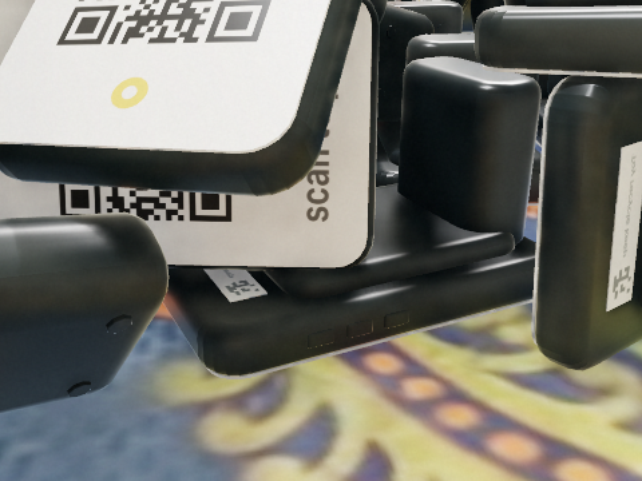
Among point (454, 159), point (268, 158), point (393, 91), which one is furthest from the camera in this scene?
point (393, 91)

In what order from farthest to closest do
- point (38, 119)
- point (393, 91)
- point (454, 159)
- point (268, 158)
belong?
point (393, 91) → point (454, 159) → point (38, 119) → point (268, 158)

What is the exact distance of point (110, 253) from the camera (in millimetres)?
196

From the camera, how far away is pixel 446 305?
283 millimetres

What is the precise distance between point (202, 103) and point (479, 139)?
0.454 feet

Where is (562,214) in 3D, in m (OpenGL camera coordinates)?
(0.075, 0.008, -0.239)

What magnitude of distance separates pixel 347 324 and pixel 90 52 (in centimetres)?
12.4

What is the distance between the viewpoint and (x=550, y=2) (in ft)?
0.78

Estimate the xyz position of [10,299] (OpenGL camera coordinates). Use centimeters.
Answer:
(-7.4, -1.4, -17.5)

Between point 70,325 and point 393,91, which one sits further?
point 393,91

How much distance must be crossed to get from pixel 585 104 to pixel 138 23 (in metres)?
0.13

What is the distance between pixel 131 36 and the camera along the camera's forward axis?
0.21 metres

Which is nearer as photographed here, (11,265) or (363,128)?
(11,265)

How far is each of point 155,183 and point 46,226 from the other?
0.099 ft

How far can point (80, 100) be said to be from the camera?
19.9 centimetres

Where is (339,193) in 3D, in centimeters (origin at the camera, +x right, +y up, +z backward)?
(0.6, 1.7, -26.8)

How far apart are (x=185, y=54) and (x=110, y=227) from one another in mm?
51

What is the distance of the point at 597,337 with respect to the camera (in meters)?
0.26

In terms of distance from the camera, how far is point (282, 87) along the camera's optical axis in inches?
7.20

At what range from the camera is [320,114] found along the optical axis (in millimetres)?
187

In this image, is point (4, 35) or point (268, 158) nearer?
point (268, 158)

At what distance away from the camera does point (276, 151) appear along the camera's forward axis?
0.580 feet

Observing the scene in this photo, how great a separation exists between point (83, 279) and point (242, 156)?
0.172 feet
